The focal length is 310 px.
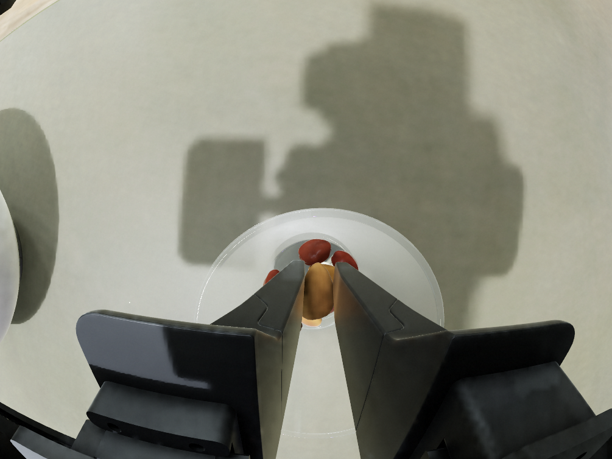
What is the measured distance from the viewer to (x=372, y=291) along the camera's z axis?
8.3 centimetres

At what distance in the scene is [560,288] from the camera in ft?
0.570

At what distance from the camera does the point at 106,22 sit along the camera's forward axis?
15.6 centimetres

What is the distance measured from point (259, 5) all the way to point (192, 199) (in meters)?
0.127

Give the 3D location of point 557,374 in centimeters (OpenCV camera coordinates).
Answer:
(4.3, 2.5, 3.8)

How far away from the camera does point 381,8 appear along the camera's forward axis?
0.523 feet

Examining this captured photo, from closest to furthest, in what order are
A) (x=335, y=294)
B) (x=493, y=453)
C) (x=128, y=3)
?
(x=493, y=453), (x=335, y=294), (x=128, y=3)

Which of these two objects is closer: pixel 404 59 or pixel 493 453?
pixel 493 453

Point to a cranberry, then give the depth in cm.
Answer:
(321, 251), 14.5 cm

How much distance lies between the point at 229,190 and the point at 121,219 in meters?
0.071

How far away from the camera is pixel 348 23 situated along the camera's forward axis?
160 millimetres

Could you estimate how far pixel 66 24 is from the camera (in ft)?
0.507

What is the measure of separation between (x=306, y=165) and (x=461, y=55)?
125 mm

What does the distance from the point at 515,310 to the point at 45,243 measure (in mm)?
324

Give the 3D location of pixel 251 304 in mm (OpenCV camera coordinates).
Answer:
(-13, 17, 71)

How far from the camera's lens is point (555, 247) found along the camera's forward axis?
0.563 feet

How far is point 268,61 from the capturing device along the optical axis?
161 millimetres
